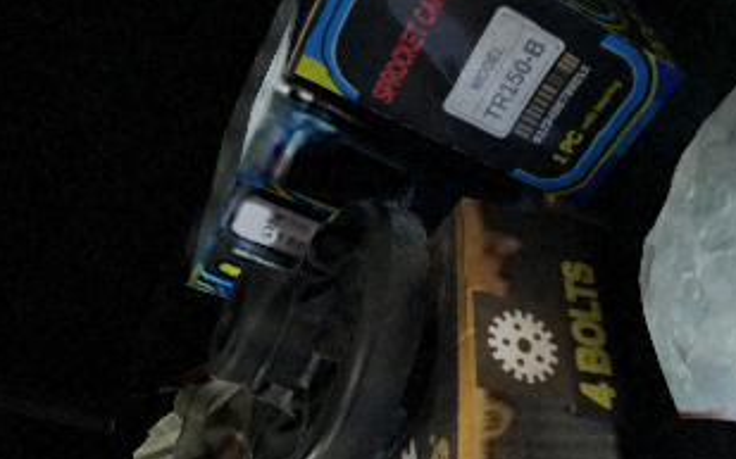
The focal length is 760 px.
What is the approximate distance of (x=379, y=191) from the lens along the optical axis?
0.382m

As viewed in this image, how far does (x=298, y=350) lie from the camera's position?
27.6 centimetres

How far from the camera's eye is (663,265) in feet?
0.630

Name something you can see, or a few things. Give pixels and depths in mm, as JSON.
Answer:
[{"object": "black orange box", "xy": [477, 422], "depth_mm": 230}, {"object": "black sprocket carrier box", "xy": [518, 1], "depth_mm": 292}, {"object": "small black hub", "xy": [322, 331], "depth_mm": 268}]

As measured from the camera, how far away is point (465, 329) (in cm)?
25.8

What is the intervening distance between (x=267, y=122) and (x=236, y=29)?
0.724 ft

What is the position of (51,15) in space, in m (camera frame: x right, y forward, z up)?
(-0.202, 0.560, 0.135)

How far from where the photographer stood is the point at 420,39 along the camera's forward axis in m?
0.300

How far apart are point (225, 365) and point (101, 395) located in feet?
1.998

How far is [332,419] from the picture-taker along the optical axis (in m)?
0.250

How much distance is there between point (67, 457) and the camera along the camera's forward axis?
906mm

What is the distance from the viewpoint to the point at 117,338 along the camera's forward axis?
2.526 feet

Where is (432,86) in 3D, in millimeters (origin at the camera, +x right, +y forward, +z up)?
(28, 312, 55)
